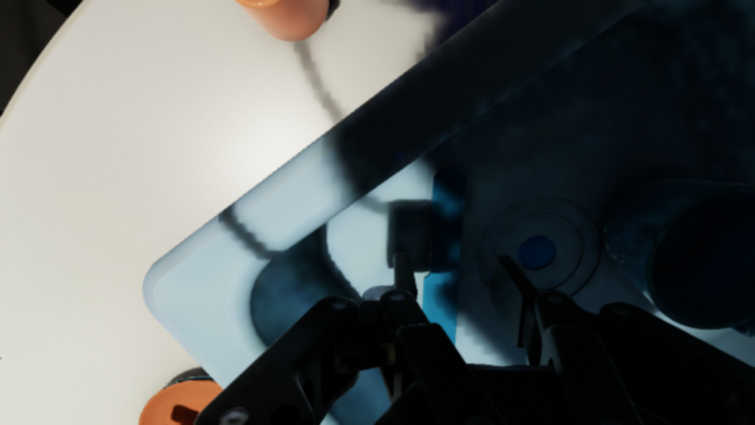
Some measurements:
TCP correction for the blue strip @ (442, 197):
Left by 0 centimeters, then up by 3 centimeters.
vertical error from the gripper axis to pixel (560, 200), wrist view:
Up by 3 centimeters.
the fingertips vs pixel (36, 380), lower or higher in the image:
Higher.
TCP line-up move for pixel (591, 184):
Right by 7 centimeters, then up by 4 centimeters.
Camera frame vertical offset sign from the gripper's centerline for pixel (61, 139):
Up.
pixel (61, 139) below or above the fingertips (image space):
Above.
